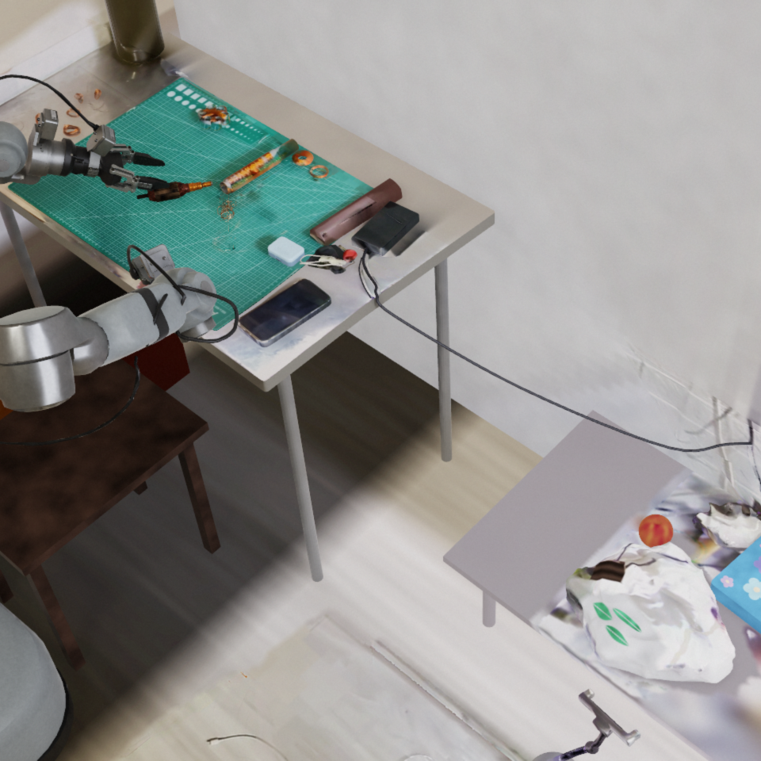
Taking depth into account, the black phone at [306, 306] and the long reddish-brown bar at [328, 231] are 0.2 m apart.
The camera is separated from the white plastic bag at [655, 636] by 2.3 m.
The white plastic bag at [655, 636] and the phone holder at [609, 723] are 0.2 m apart.
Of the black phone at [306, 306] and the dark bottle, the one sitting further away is the dark bottle.
